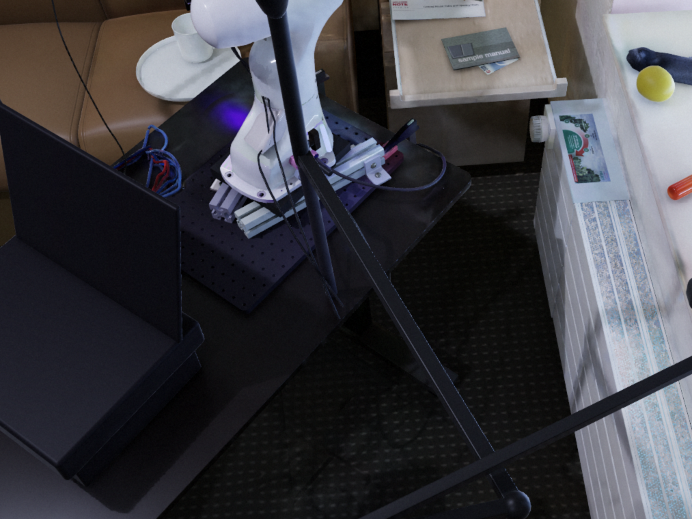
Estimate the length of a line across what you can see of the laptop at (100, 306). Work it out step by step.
True size ≈ 48.9 cm
Opposite edges: (100, 159), (100, 473)
Apparent size = 473 - 159 = 314 px
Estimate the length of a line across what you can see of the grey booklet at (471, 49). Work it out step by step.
True size ≈ 15.2 cm
Opposite edges: (447, 54), (512, 42)
Apparent size = √((512 - 447)² + (54 - 42)²) = 66 px
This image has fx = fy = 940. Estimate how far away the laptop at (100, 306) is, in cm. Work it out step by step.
Depth = focal length × true size / apparent size = 940 × 48.9 / 314 = 146.4 cm
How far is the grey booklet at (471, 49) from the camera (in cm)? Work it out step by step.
Depth = focal length × true size / apparent size = 940 × 15.2 / 66 = 216.5 cm
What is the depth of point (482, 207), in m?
2.721
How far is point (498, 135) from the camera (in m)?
2.613
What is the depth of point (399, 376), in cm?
239.7
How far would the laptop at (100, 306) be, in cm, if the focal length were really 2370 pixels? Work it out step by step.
Depth = focal length × true size / apparent size = 2370 × 48.9 / 314 = 369.1 cm
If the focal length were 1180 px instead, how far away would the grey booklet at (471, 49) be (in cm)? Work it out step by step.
Depth = focal length × true size / apparent size = 1180 × 15.2 / 66 = 271.8 cm
